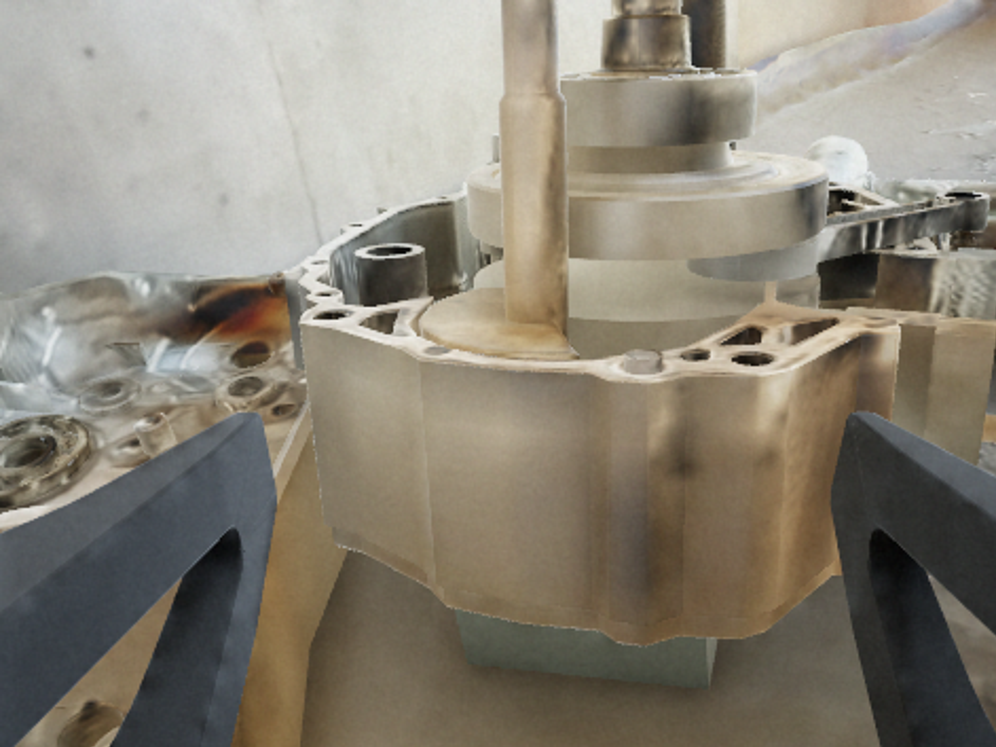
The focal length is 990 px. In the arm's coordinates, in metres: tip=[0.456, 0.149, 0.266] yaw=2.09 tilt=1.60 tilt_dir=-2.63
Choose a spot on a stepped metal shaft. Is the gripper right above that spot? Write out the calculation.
Stepped metal shaft: pixel (525, 140)
Spot straight below the gripper: below the picture
Error right in the picture: about -0.005 m
Error up in the picture: about 0.124 m
Picture right, in the arm's axes = (cos(yaw), sin(yaw)) = (cos(2.09), sin(2.09)) = (-0.496, 0.868)
Picture up, in the arm's axes = (-sin(yaw), cos(yaw)) = (-0.868, -0.496)
Move = error right * picture right + error up * picture up = -0.005 * (-0.496, 0.868) + 0.124 * (-0.868, -0.496) = (-0.105, -0.066) m
Goal = tip + move = (0.456, 0.149) + (-0.105, -0.066) = (0.351, 0.083) m
Length of the move = sqrt((-0.105)^2 + (-0.066)^2) = 0.124 m
Lined up (within 0.02 m)? 0.124 >= 0.02, so no
